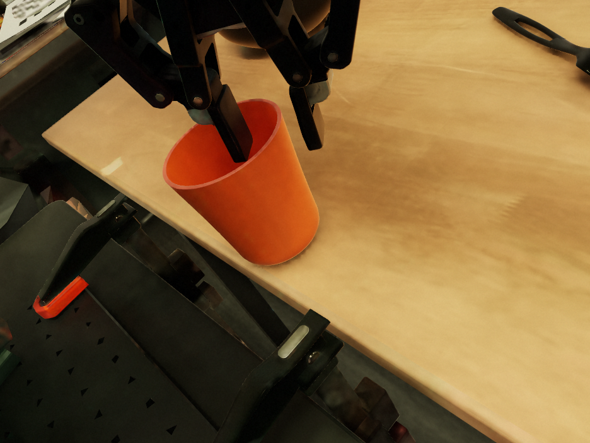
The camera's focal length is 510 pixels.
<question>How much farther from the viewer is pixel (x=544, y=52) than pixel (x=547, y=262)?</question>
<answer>My estimate is 114 millimeters.</answer>
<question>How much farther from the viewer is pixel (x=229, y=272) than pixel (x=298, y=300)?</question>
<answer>My estimate is 601 millimeters.</answer>
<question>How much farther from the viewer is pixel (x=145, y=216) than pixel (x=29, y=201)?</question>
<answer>My estimate is 1336 millimeters.</answer>
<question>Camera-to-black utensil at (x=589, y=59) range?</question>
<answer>Looks like 313 millimeters.</answer>
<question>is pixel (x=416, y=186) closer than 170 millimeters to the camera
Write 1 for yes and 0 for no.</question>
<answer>0</answer>
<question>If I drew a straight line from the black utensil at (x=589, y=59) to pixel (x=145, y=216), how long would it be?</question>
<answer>1792 millimeters</answer>
